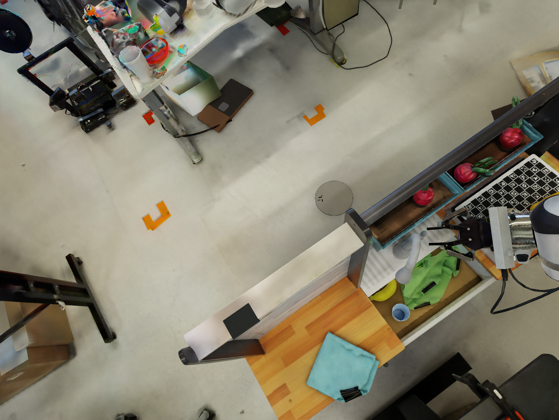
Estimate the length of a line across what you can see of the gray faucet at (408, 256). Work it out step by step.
Real span ≈ 13.0 cm
Edges: (402, 284), (413, 234)
Span in the image = √((413 - 402)² + (284 - 234)²) = 51 px
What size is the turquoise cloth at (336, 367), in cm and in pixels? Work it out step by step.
Real span ≈ 15.7 cm
Edges: (316, 358), (371, 384)
Span in the image = √((371 - 316)² + (384 - 358)²) = 61 px
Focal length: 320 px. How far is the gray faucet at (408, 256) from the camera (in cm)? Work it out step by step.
Depth = focal length × real span / span in the image = 320 × 13.0 / 51 = 81.6 cm
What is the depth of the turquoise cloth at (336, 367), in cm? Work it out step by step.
Depth = focal length × real span / span in the image = 320 × 15.7 / 61 = 82.4 cm
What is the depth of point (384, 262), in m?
0.96
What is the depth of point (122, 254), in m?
1.75
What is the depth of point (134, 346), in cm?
157.2
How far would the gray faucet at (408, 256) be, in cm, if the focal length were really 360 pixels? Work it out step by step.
Depth = focal length × real span / span in the image = 360 × 13.0 / 51 = 91.8 cm
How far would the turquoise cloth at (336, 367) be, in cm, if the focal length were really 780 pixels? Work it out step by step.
Depth = focal length × real span / span in the image = 780 × 15.7 / 61 = 200.8 cm
